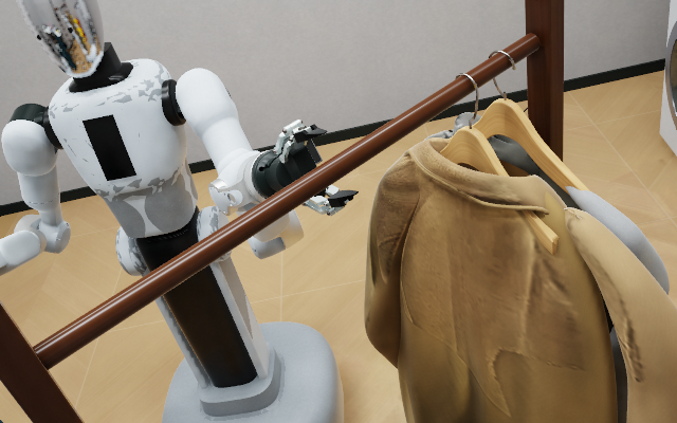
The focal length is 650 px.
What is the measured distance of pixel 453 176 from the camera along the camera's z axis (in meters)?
0.861

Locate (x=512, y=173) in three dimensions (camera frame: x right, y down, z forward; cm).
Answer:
(23.5, -5.1, 87.7)

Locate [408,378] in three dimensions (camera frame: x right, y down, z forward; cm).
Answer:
(14.1, 33.4, 130.5)

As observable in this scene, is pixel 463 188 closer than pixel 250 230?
No

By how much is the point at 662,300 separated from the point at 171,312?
50.59 inches

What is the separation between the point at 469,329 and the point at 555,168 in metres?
0.301

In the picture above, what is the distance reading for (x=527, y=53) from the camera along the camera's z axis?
2.809ft

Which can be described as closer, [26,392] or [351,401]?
[26,392]

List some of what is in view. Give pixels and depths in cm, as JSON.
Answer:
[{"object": "light wooden hanger", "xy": [500, 122], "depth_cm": 90.2}, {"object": "dark brown clothes rack", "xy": [30, 392], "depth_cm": 56.5}]

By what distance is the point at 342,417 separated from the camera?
80.98 inches

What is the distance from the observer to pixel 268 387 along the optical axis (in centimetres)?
191.1

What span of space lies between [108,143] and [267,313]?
4.554 ft

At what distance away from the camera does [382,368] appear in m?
2.297

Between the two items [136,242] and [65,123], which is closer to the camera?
[65,123]

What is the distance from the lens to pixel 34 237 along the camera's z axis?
158.4 centimetres

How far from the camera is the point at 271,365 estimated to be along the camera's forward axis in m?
1.971

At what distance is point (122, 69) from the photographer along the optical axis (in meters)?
1.416

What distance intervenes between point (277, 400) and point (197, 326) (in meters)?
0.374
